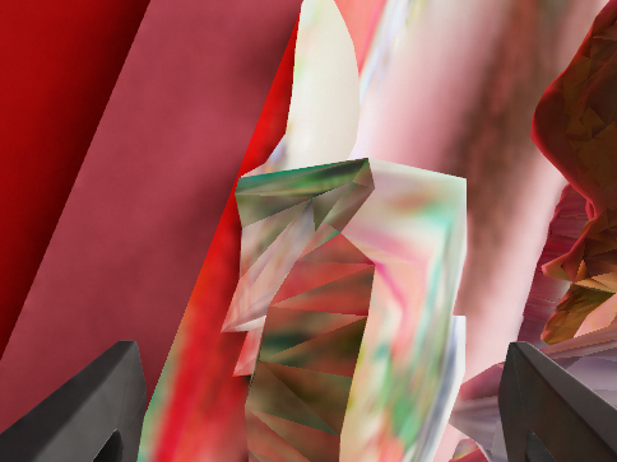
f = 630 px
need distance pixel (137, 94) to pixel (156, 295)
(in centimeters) Approx. 5.2 centimeters
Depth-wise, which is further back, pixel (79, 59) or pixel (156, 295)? Pixel (79, 59)
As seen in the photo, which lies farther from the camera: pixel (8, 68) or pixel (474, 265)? Pixel (474, 265)
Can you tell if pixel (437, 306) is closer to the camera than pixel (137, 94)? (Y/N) Y
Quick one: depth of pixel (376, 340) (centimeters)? Approx. 8.0 centimeters
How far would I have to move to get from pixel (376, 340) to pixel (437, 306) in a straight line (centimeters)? Approx. 2.2 centimeters
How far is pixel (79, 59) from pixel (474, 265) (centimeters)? Approx. 27.7 centimeters
